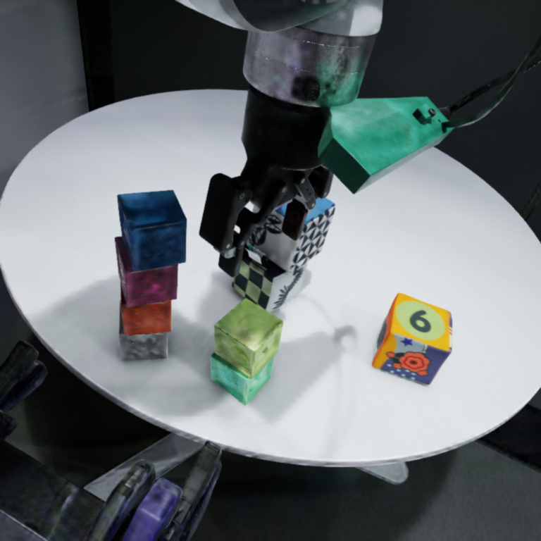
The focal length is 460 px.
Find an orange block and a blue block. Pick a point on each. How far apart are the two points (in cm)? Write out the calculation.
Orange block: at (142, 320), depth ≈ 51.6 cm
Blue block: at (165, 225), depth ≈ 43.0 cm
Difference in the image plane ≈ 10.8 cm
Depth difference = 51.6 - 43.0 = 8.6 cm
Straight-line distance = √(difference in the image plane² + depth difference²) = √(10.8² + 8.6²) = 13.8 cm
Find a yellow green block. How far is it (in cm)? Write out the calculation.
Location: (245, 342)
Edge pixels: (228, 362), (266, 310)
Apparent size = √((266 - 228)² + (362 - 310)²) = 64 px
True size ≈ 7.2 cm
Depth = focal length · true size / apparent size = 460 · 7.2 / 64 = 51.8 cm
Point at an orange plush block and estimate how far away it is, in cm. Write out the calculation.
Location: (423, 333)
Edge pixels: (402, 376), (429, 303)
Apparent size = √((429 - 402)² + (376 - 303)²) = 78 px
True size ≈ 10.1 cm
Depth = focal length · true size / apparent size = 460 · 10.1 / 78 = 59.6 cm
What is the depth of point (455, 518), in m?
1.239
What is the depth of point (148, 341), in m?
0.547
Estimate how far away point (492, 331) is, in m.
0.708
